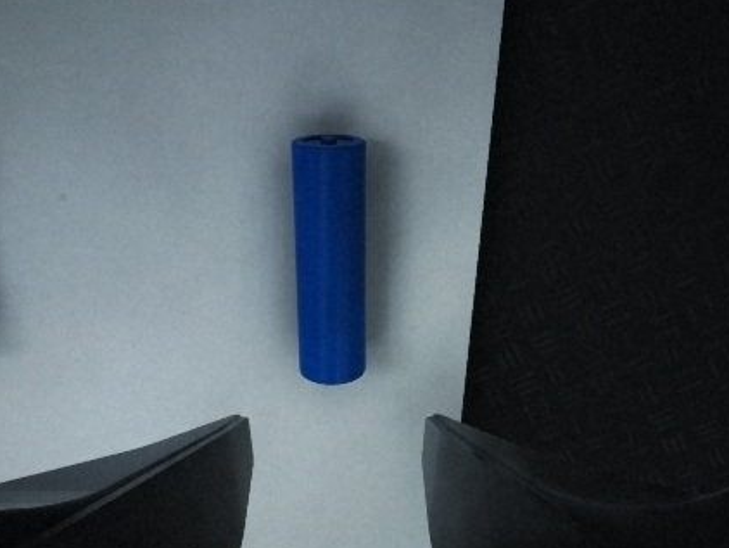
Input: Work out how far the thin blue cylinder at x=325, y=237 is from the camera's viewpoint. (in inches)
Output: 5
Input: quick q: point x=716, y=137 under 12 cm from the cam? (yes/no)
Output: No
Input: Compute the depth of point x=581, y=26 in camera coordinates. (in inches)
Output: 5
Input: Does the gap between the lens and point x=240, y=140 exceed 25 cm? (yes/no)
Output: No
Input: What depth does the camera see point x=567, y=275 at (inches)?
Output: 6
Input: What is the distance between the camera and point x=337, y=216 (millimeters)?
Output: 131
